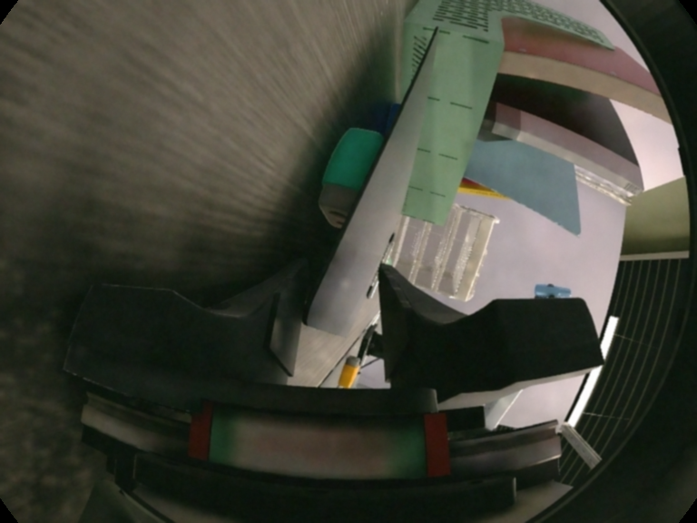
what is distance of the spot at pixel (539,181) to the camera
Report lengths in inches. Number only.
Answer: 15.0
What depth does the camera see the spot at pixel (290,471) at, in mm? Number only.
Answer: 26
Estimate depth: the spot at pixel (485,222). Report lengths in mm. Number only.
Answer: 660
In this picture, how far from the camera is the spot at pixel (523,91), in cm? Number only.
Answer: 27.2
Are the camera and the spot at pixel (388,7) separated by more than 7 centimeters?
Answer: Yes
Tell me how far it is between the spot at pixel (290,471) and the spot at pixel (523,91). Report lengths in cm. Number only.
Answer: 40.7
